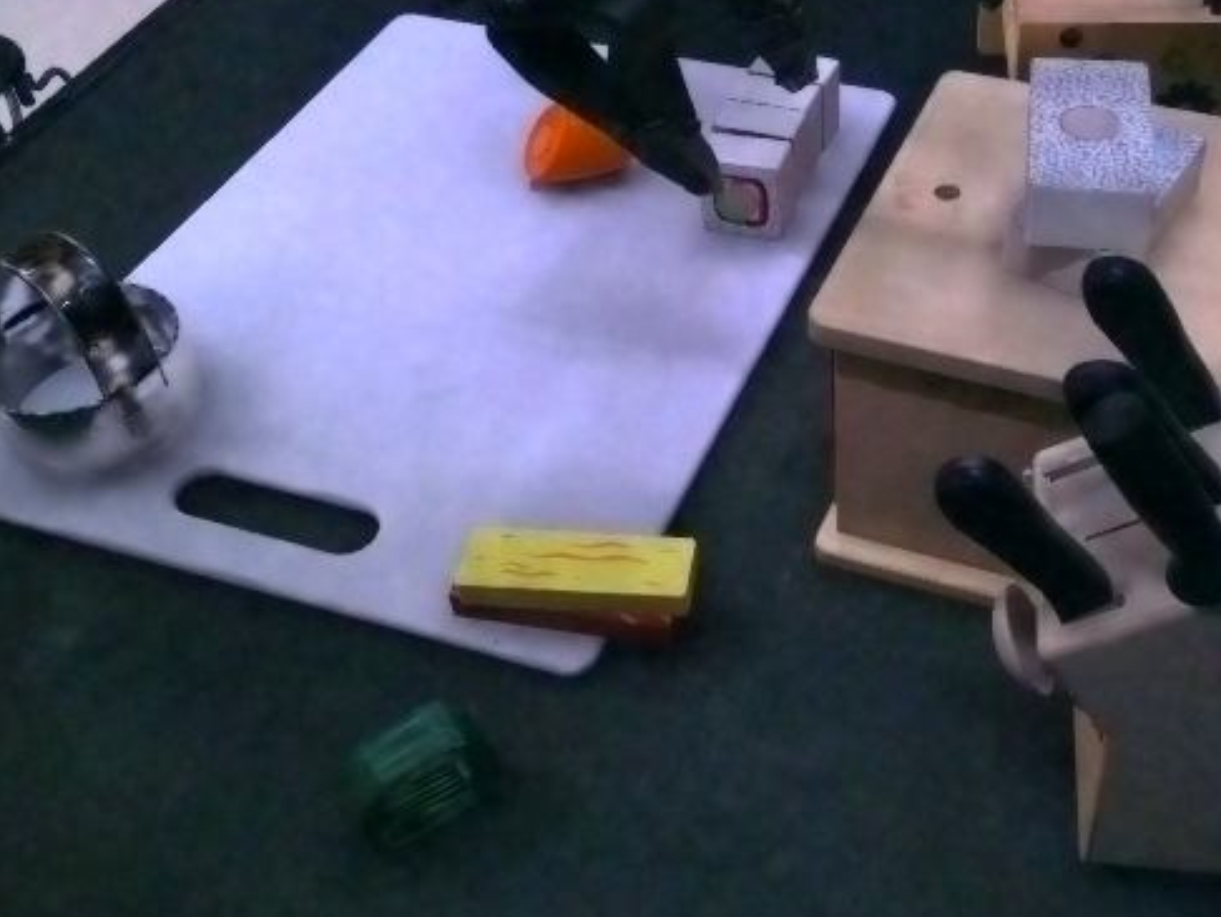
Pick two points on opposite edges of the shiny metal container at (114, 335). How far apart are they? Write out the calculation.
Physical size ~ 8.8 cm
Edge pixels: (17, 246), (141, 464)
Size in pixels = sqrt((141 - 17)**2 + (464 - 246)**2) = 251 px
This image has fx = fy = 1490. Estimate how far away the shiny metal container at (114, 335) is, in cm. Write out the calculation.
Depth = focal length * physical size / size in pixels = 1490 * 8.8 / 251 = 52.2 cm
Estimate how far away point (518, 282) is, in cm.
62.7
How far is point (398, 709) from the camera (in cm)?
48.1
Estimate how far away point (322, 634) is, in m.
0.503
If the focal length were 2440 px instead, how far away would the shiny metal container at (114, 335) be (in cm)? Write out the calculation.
Depth = focal length * physical size / size in pixels = 2440 * 8.8 / 251 = 85.5 cm
